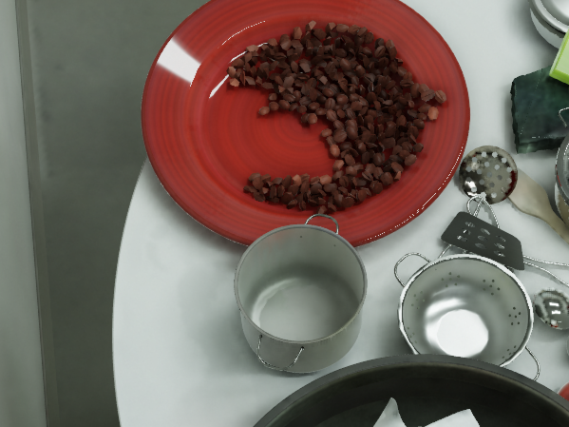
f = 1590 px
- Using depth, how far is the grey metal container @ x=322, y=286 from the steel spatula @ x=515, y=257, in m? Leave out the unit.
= 0.15
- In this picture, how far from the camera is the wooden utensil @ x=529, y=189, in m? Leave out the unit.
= 1.24
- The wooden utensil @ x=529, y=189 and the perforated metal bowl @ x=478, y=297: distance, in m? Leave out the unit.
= 0.11
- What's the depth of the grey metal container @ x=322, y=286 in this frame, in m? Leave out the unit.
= 1.21
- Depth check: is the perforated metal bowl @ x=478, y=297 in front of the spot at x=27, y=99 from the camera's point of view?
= Yep.
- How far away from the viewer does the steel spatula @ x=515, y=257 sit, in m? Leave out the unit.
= 1.21
